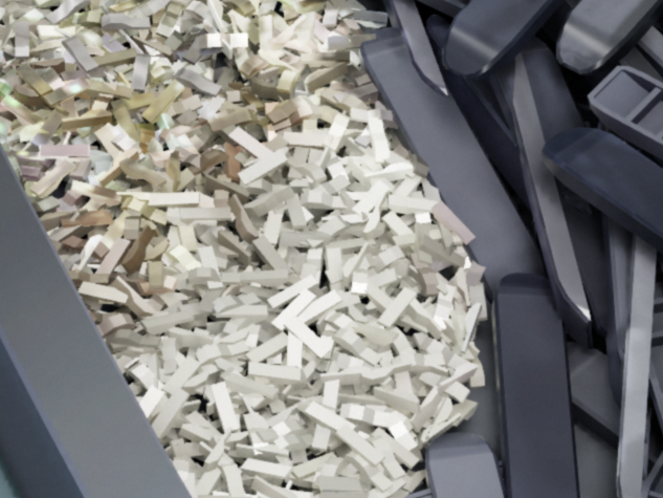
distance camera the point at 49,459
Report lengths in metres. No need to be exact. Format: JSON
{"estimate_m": 0.63}
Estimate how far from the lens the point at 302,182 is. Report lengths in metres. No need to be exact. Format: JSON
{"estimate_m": 0.68}
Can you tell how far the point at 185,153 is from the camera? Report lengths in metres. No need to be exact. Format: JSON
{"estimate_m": 0.68}
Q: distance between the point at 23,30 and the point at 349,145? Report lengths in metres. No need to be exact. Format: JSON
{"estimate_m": 0.06}
